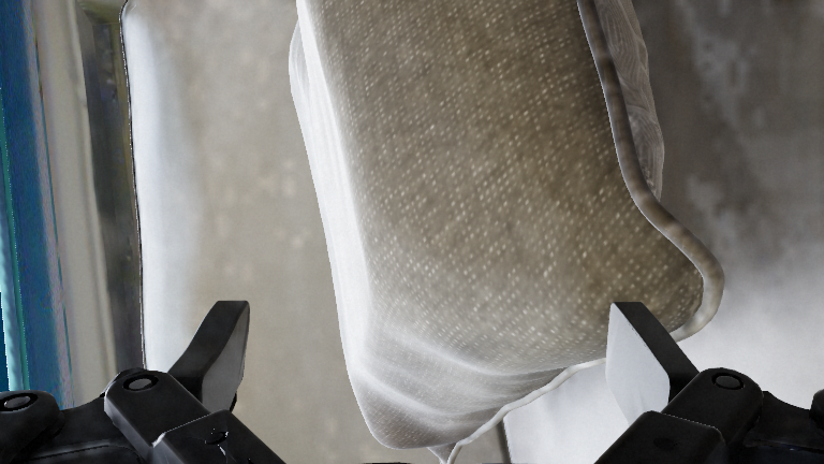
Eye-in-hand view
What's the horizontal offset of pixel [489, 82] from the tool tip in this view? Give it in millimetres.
24 millimetres to the right or so.
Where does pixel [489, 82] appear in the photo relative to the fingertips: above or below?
In the photo, pixel [489, 82] is above the fingertips.
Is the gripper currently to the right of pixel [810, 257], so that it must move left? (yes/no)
No.
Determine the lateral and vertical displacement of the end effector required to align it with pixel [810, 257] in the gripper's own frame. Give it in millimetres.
It's 163 millimetres to the right and 22 millimetres down in the gripper's frame.
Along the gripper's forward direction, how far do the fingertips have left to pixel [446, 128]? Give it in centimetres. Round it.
I'd say 8 centimetres.
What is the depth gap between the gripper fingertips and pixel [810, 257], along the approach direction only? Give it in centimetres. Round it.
11 centimetres from the fingertips.
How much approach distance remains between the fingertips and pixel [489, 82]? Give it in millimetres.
82 millimetres in the pointing direction.
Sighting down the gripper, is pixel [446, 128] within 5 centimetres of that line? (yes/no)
Yes.
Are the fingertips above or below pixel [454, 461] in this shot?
The fingertips appear above pixel [454, 461] in the shot.
